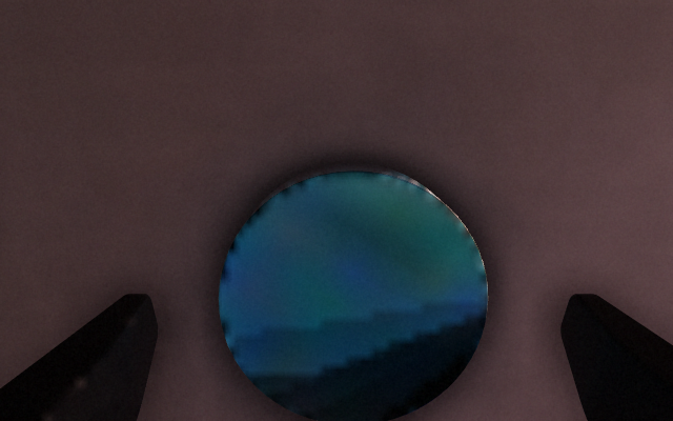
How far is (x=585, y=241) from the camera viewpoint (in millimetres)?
107

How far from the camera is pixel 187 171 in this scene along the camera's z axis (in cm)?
10.4

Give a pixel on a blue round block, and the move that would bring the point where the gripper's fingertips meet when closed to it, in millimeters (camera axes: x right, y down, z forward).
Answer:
[341, 318], offset (-4, 1, -1)

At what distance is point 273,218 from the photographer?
0.09 metres

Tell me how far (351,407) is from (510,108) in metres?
0.07

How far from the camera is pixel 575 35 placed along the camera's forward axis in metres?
0.10

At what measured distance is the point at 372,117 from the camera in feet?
0.33

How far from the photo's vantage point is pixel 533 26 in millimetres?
98

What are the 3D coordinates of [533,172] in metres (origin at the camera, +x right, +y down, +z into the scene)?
(0.041, -0.008, 0.104)

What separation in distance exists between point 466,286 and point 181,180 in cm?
6.1

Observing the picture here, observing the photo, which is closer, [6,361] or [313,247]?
[313,247]

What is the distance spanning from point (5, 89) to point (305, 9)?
6.2 centimetres

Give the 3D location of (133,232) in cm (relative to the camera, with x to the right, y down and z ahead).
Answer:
(-4.3, 0.5, 10.6)

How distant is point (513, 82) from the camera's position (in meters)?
0.10

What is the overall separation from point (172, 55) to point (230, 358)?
0.07 metres

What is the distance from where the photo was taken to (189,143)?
103 millimetres

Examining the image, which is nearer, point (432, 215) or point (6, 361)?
point (432, 215)
